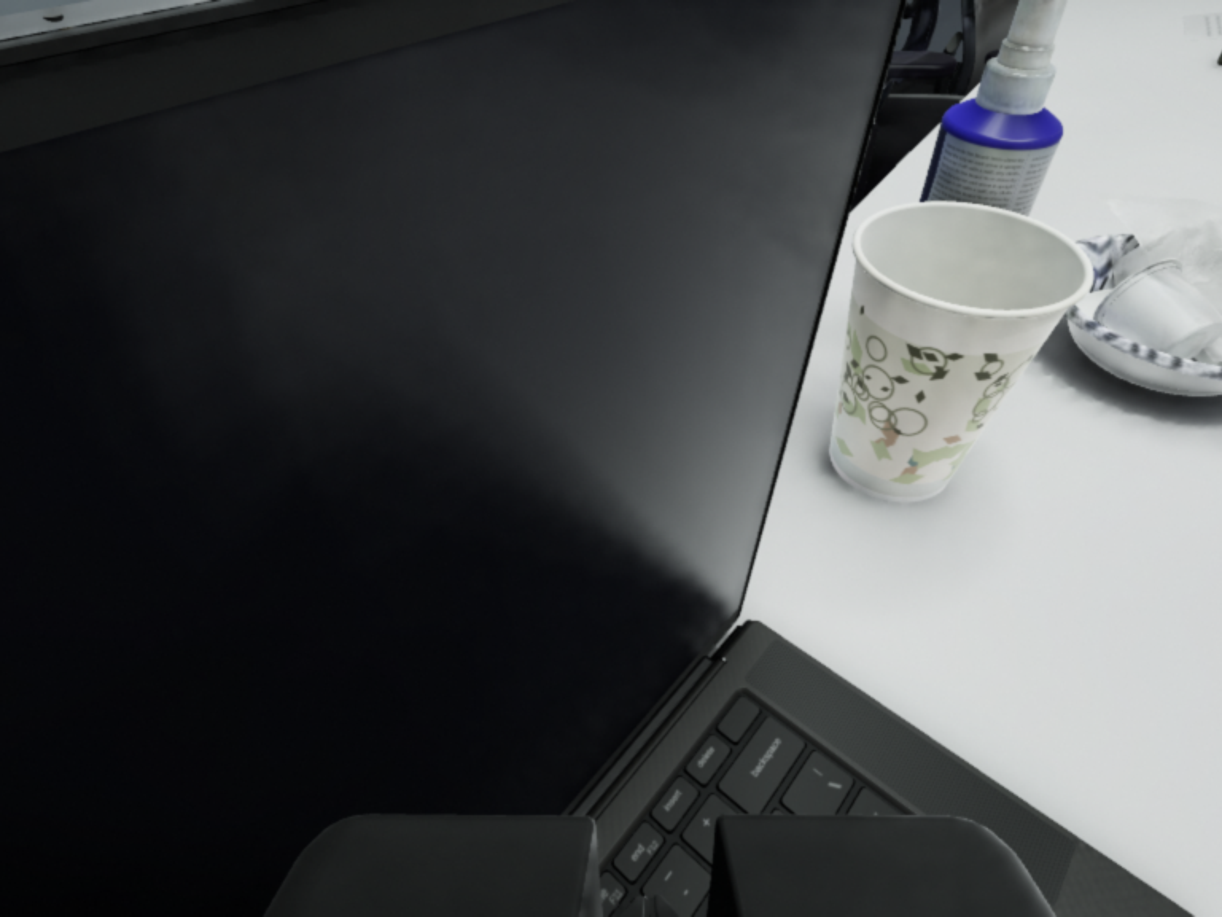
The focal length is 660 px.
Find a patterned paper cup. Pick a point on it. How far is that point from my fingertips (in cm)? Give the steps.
Where the fingertips would meet: at (648, 914), depth ≈ 13.8 cm
Patterned paper cup: at (918, 290), depth ≈ 31.2 cm
Ahead = object depth - fingertip depth = 31.2 - 13.8 = 17.4 cm
Right of the fingertips ≈ 13.3 cm
Down from the fingertips ≈ -17.5 cm
Straight-line distance = √(ahead² + right² + down²) = √(17.4² + 13.3² + (-17.5)²) = 28.0 cm
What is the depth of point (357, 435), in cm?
6.8
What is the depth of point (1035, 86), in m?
0.276
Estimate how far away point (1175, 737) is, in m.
0.238
